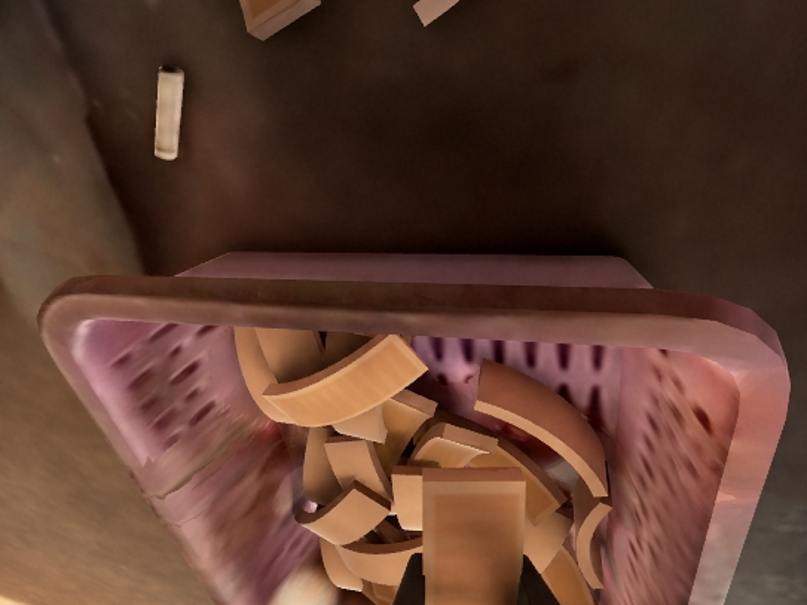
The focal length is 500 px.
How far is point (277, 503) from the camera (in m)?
0.255
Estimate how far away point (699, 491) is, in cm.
13.7
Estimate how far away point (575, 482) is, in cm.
22.6
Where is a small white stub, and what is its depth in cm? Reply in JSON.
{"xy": [165, 91], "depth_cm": 16.4}
